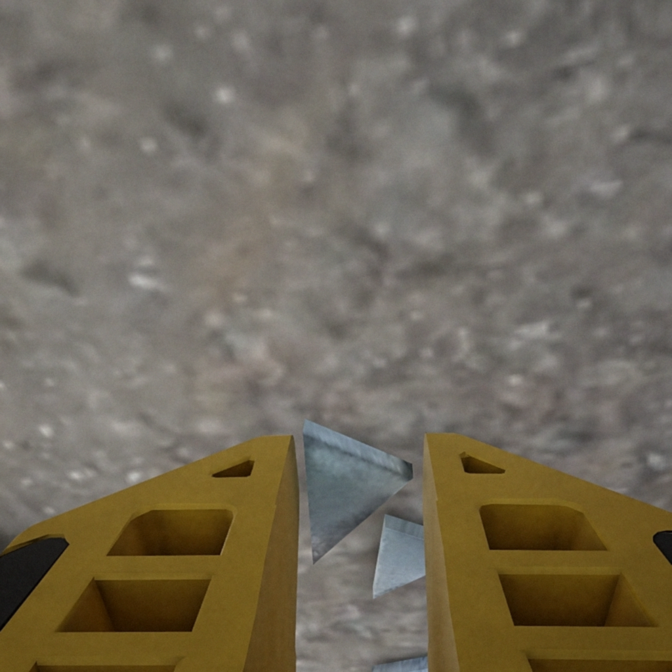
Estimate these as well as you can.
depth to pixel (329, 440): 92 millimeters.
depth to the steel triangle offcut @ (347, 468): 94 millimeters.
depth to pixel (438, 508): 72 millimeters.
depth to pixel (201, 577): 62 millimeters.
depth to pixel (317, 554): 105 millimeters.
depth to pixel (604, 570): 61 millimeters.
